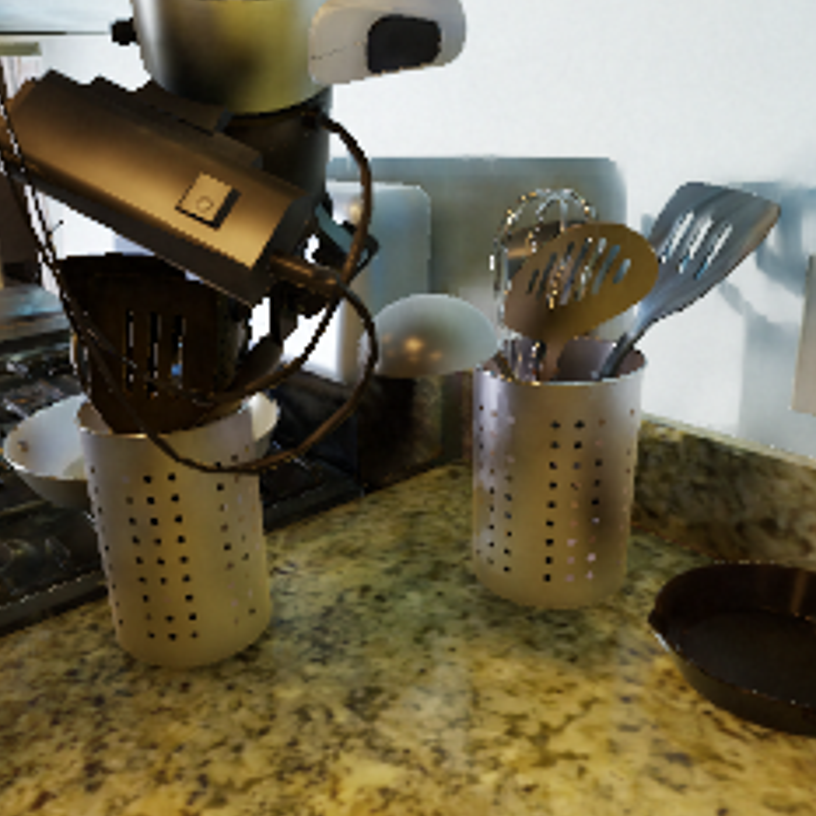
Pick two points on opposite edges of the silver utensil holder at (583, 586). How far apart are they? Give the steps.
Physical size ≈ 11.2 cm
Edges: (473, 472), (633, 472)
Size in pixels = 633 − 473 = 160 px
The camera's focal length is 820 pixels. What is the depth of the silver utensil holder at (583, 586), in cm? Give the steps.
Distance = focal length × physical size ÷ size in pixels = 820 × 11.2 ÷ 160 = 57.4 cm
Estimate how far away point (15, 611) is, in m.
0.643
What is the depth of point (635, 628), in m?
0.583
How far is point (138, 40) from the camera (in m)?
0.322
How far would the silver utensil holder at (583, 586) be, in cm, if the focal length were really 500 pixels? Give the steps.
Distance = focal length × physical size ÷ size in pixels = 500 × 11.2 ÷ 160 = 35.0 cm
